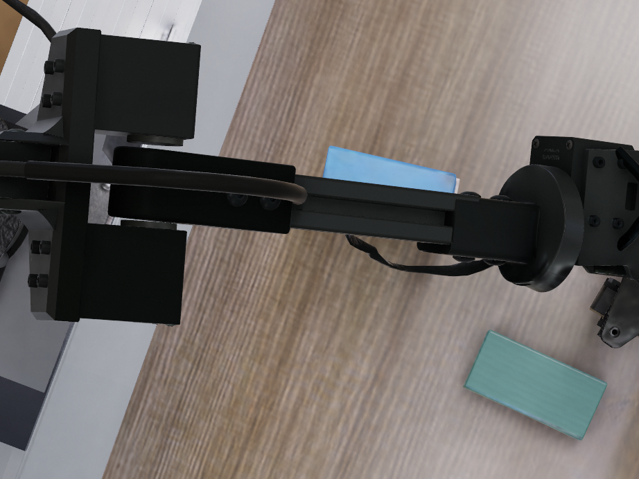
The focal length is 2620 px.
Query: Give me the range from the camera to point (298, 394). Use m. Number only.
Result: 1.27
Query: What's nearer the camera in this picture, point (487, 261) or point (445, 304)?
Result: point (487, 261)
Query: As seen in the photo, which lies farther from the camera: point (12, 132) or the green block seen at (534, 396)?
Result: green block seen at (534, 396)
